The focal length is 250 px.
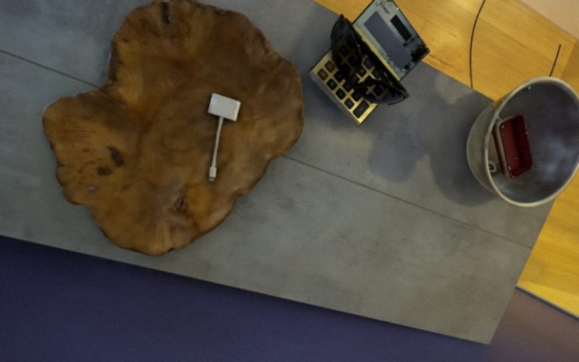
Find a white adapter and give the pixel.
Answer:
(218, 106)

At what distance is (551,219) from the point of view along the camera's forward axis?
61.37 inches

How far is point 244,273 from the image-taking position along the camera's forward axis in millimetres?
393

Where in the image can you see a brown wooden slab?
(150, 185)

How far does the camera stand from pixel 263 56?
0.307 m

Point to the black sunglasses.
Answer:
(348, 42)

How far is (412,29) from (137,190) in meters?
0.418

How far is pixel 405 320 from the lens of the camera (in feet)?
1.550

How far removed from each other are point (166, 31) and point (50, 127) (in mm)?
165

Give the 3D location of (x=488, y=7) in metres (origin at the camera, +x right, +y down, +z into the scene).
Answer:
(1.012, -0.878, 1.255)

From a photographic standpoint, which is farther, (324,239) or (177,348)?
(324,239)

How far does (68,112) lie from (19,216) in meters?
0.165

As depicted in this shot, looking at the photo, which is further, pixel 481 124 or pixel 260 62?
pixel 481 124

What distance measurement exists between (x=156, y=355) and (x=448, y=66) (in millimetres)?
1577

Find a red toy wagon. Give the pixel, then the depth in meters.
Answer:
(514, 127), 0.419 meters

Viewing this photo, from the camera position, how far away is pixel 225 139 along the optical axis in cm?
34.7

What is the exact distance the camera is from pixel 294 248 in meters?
0.404

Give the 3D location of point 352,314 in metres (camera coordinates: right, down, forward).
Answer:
(0.118, 0.252, 0.465)

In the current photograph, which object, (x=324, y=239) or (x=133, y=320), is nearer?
(x=133, y=320)

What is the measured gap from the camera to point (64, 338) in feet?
0.800

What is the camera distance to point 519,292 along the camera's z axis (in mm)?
1141
